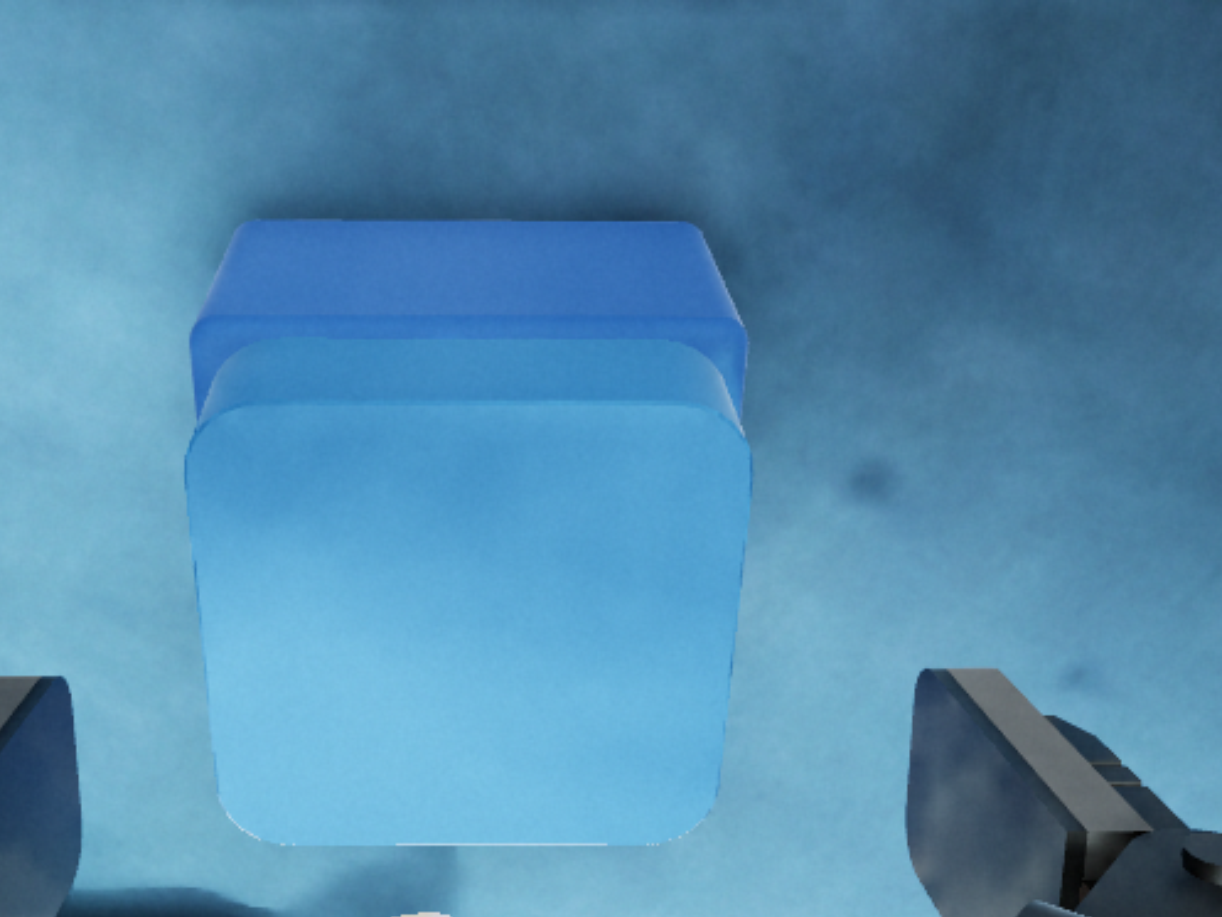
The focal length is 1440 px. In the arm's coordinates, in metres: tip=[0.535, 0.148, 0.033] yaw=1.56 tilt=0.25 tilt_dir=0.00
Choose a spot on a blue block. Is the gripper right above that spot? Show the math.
Blue block: at (524, 665)
Spot straight below the gripper: (490, 655)
Offset right in the picture ≈ 0.004 m
Offset up in the picture ≈ -0.002 m
Picture right, in the arm's axes = (cos(yaw), sin(yaw)) = (cos(1.56), sin(1.56)) = (0.011, 1.000)
Picture up, in the arm's axes = (-sin(yaw), cos(yaw)) = (-1.000, 0.011)
Move = offset right × picture right + offset up × picture up = 0.004 × (0.011, 1.000) + (-0.002) × (-1.000, 0.011) = (0.002, 0.004) m
Goal = tip + move = (0.535, 0.148) + (0.002, 0.004) = (0.537, 0.152) m
Length of the move = √(0.002² + 0.004²) = 0.004 m
Lined up (within 0.02 m)? 0.004 < 0.02, so yes
